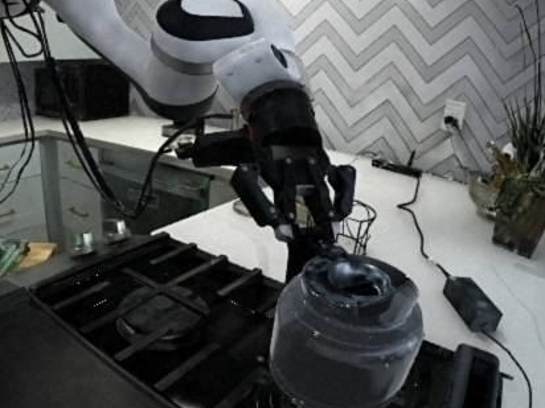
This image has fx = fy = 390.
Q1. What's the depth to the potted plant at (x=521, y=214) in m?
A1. 0.77 m

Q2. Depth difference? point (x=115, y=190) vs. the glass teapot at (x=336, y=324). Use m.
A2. 1.27 m

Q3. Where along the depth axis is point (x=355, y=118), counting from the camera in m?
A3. 1.57 m

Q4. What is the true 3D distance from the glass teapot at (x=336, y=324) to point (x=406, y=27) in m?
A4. 1.44 m

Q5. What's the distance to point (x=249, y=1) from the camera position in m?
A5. 0.44 m

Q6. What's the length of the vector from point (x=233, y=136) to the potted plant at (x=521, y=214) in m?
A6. 0.70 m

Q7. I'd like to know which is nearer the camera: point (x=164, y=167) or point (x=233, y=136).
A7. point (x=233, y=136)

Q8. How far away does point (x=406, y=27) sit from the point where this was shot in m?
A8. 1.36 m

